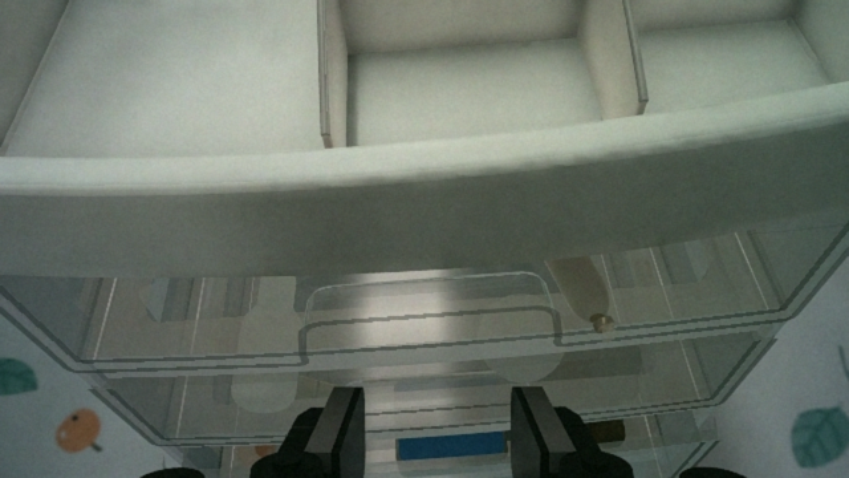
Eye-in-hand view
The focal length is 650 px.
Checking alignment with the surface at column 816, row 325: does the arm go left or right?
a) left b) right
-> b
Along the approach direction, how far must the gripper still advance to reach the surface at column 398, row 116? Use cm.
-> 1.4 cm.
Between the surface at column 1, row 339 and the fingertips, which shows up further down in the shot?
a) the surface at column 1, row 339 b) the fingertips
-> b
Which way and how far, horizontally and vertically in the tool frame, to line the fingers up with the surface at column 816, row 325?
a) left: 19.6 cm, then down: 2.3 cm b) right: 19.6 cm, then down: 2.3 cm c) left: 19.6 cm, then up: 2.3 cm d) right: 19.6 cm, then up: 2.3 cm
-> b
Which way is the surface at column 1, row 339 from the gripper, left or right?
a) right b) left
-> b
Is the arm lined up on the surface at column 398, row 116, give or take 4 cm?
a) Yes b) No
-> b
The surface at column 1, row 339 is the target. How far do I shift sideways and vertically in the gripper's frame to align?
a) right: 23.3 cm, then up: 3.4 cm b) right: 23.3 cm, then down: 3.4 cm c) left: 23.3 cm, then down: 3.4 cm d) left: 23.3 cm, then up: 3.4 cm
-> c
